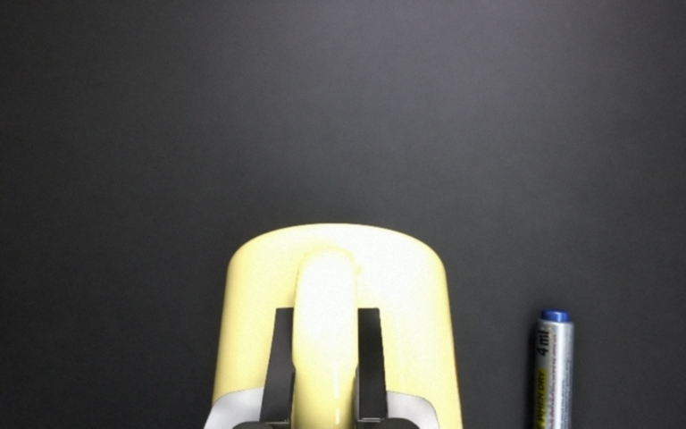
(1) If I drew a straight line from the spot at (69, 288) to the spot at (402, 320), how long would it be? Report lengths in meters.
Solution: 0.191 m
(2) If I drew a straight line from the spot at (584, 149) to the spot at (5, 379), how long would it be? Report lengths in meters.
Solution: 0.321 m
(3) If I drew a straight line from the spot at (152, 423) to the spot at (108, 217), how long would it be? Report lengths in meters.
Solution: 0.107 m
